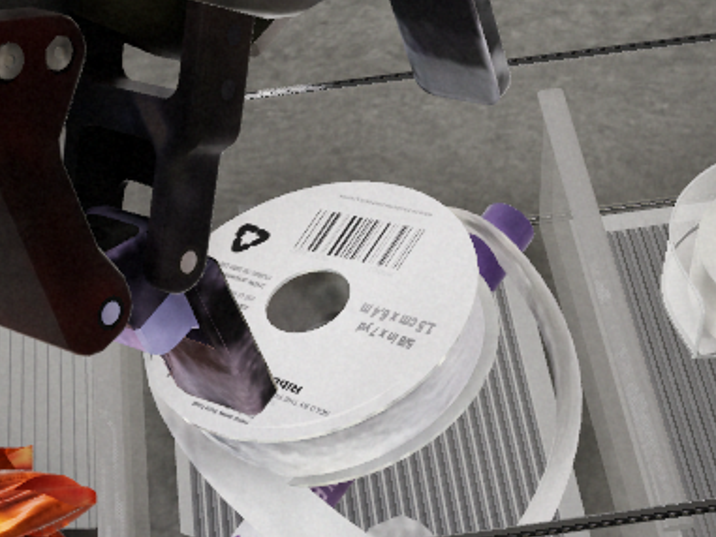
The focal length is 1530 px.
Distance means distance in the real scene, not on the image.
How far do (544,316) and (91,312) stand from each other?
0.16 metres

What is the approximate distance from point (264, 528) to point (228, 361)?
7.2 cm

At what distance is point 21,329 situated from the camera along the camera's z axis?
0.25 m

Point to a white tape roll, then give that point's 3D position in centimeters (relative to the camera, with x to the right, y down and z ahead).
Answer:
(711,290), at (8.6, 0.5, 37.2)

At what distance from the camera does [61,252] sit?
23.3 centimetres

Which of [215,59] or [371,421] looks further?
[371,421]

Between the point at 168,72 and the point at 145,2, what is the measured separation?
0.22 meters

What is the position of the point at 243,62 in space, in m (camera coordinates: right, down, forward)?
(-0.019, -0.034, 0.252)

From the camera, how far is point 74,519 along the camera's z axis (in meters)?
0.35

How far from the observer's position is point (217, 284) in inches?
10.64

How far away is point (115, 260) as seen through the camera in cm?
25.2

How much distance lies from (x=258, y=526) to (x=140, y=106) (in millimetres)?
121

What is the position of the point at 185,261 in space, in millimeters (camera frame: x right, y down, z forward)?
(-29, -1, 258)

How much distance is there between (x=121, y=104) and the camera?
0.840 feet

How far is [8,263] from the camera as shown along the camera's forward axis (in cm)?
23.6

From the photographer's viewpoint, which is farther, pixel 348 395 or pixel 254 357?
pixel 348 395

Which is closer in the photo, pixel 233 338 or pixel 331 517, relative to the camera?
pixel 233 338

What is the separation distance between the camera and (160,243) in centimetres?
25.4
